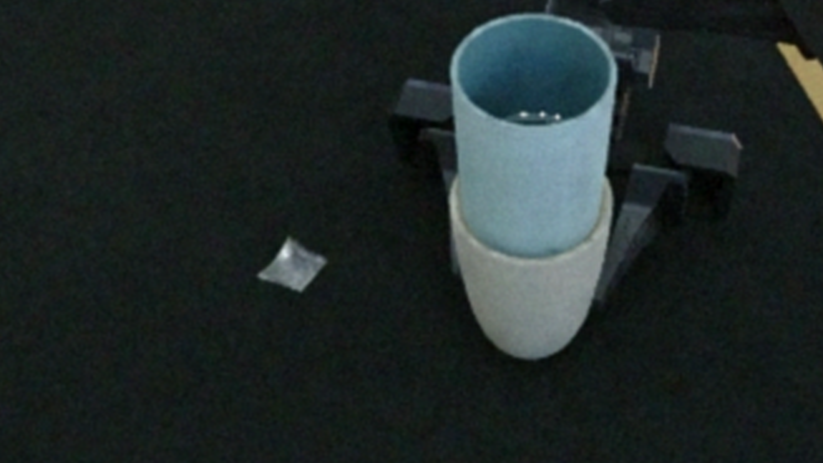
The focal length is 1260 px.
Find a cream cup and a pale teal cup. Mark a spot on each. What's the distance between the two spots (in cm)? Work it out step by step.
Cream cup: pixel (522, 315), depth ≈ 62.2 cm
Pale teal cup: pixel (552, 71), depth ≈ 58.5 cm
Difference across the image ≈ 11.8 cm
Depth difference = 62.2 - 58.5 = 3.7 cm
Distance = √(difference across the image² + depth difference²) = √(11.8² + 3.7²) = 12.4 cm
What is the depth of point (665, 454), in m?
0.642
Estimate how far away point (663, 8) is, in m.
0.432
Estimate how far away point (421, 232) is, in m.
0.729
